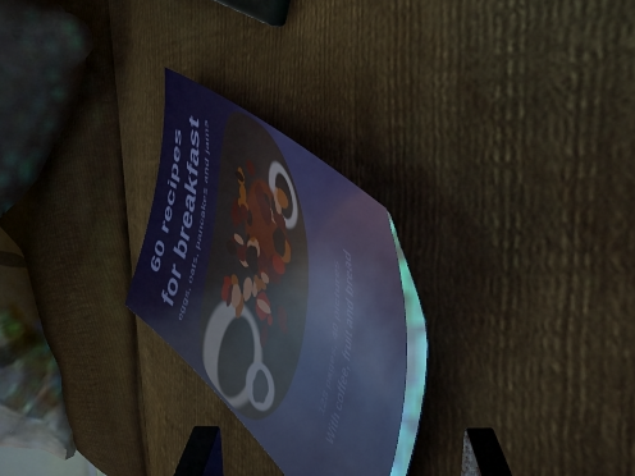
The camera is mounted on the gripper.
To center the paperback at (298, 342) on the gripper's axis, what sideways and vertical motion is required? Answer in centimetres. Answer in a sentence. To line the gripper up with the paperback at (298, 342) in its own frame, it should move 2.1 centimeters to the left and 1.8 centimeters down.
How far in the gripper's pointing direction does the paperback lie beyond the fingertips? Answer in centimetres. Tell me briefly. About 9.0 centimeters, forward only.
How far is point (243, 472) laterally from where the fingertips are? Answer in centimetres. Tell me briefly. 6.0 centimeters to the left to line up with point (243, 472).
